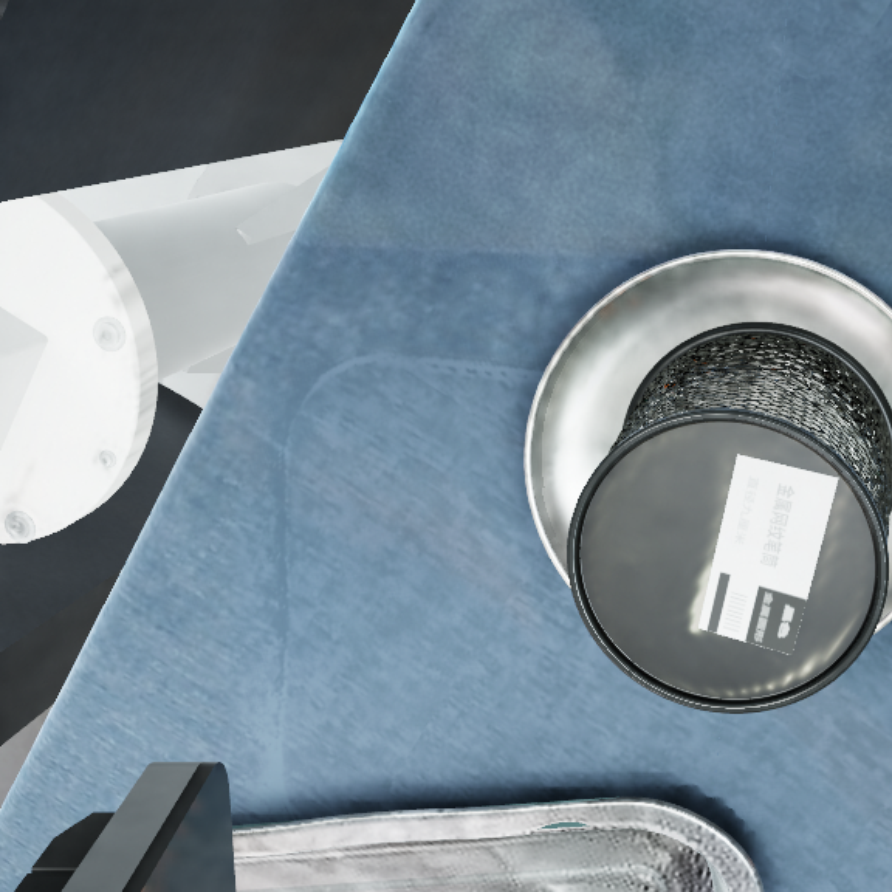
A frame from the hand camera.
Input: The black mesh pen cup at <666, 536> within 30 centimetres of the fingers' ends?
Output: Yes.
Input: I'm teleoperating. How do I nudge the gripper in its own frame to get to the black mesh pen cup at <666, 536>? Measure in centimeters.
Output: Move the gripper 1.3 centimetres right, 3.2 centimetres down and 20.4 centimetres forward.
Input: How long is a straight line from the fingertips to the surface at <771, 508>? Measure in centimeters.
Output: About 20.3 centimetres from the surface at <771, 508>.
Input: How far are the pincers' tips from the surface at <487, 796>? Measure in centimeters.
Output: Approximately 36.6 centimetres.
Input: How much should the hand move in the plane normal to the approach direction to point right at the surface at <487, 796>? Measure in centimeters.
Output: To center the surface at <487, 796> on the tool axis, the gripper moves 4.4 centimetres left and 16.6 centimetres down.
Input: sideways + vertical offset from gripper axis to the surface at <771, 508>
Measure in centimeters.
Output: In the tool frame, pointing the fingers straight at the surface at <771, 508> calls for a shift of 3.9 centimetres right and 2.3 centimetres down.
